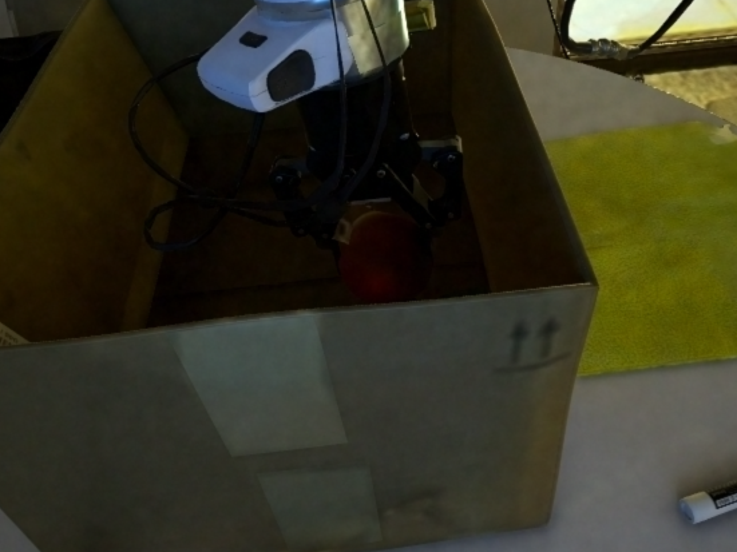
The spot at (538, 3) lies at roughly 2151 mm from the camera.
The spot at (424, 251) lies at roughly 500 mm from the camera.
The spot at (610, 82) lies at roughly 904 mm from the camera.
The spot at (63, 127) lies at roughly 515 mm from the camera.
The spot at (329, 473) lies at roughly 399 mm from the camera.
